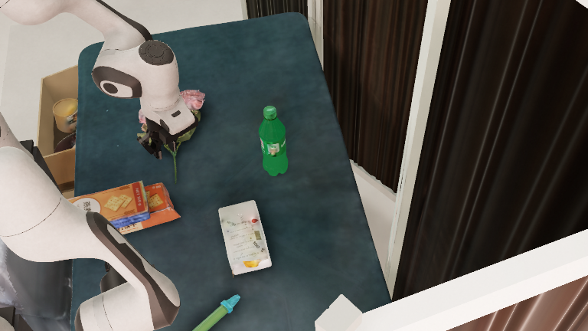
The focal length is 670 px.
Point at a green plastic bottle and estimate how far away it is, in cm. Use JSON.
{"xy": [276, 142], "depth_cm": 161.0}
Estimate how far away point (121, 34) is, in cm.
143.3
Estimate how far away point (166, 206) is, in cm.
161.8
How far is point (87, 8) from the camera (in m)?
1.394
